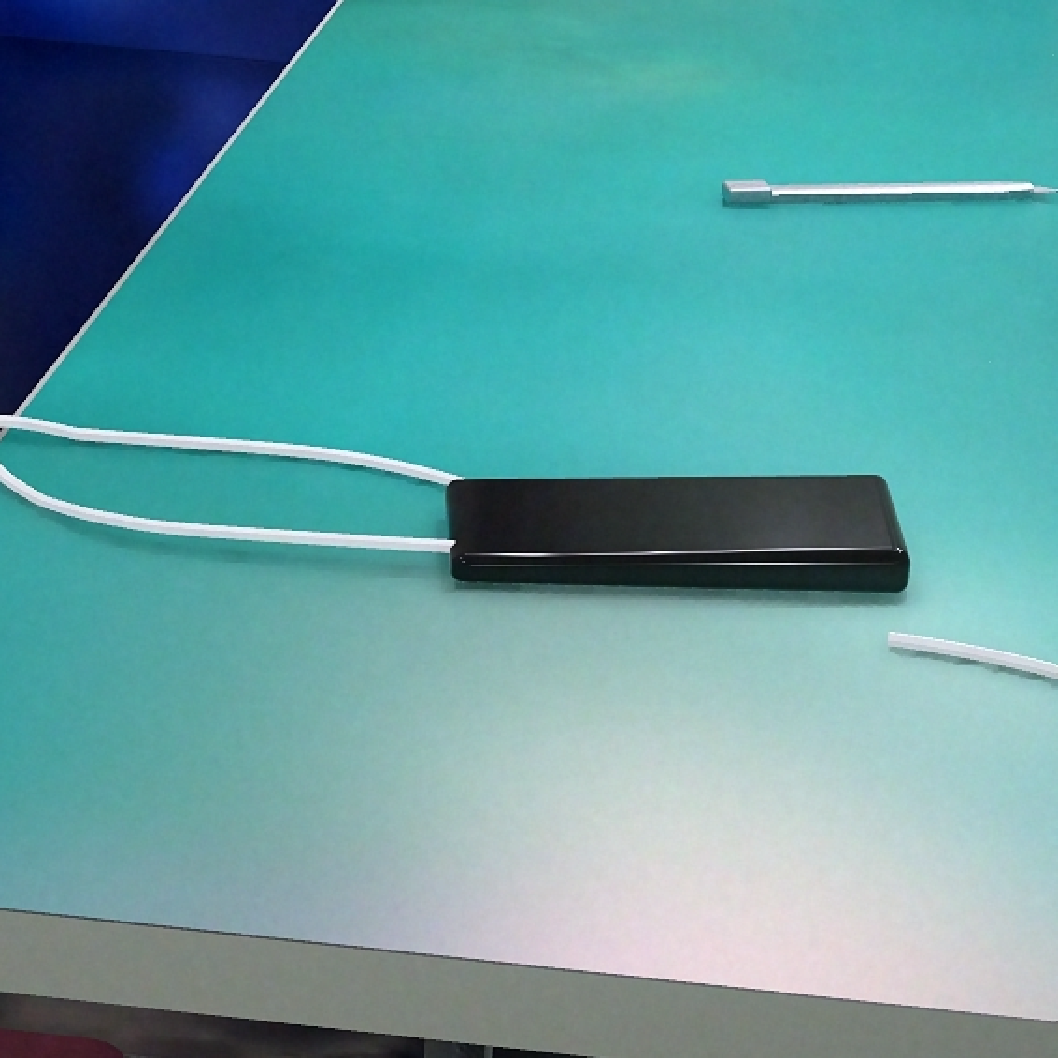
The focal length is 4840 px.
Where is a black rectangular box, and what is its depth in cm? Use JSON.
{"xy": [494, 528], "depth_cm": 168.2}
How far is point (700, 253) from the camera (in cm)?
204.5
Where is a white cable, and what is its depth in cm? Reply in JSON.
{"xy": [1045, 666], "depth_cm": 159.7}
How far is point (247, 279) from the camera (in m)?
1.99
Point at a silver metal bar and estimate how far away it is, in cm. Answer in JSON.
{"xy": [782, 197], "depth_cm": 211.8}
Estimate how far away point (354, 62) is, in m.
2.33
